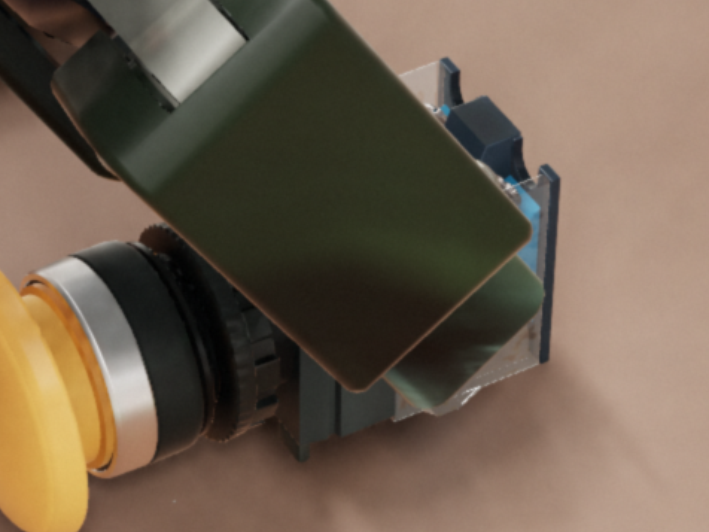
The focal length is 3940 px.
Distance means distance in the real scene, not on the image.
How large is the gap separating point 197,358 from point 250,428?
0.099 feet

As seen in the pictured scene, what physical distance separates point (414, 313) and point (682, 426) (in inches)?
4.52

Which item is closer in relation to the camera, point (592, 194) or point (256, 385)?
point (256, 385)

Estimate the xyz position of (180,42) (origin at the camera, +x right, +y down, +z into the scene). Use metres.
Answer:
(-0.017, -0.022, 0.390)

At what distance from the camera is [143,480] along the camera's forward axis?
528 mm

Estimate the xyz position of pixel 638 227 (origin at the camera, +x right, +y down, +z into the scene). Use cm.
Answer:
(4.0, -0.6, 56.3)

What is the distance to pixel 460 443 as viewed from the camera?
532 millimetres

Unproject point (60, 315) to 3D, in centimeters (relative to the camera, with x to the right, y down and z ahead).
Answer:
(-3.8, 0.6, 50.4)

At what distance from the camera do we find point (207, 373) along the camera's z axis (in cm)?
50.8

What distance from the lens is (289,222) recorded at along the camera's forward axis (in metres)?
0.405

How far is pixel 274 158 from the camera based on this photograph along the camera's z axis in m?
0.397

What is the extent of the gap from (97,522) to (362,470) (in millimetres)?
36

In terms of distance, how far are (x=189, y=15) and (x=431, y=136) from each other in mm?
32

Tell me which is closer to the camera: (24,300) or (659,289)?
(24,300)

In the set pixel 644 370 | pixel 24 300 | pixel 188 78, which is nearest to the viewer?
pixel 188 78

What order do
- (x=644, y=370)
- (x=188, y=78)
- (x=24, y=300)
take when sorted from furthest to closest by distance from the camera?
(x=644, y=370) > (x=24, y=300) > (x=188, y=78)

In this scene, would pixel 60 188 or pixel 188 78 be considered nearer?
pixel 188 78

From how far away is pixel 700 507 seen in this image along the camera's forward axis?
1.717 feet

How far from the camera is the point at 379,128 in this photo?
40.4cm

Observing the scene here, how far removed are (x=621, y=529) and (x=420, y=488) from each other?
28 mm

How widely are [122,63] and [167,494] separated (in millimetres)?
141

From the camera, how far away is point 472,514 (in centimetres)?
52.3

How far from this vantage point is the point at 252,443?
0.532m
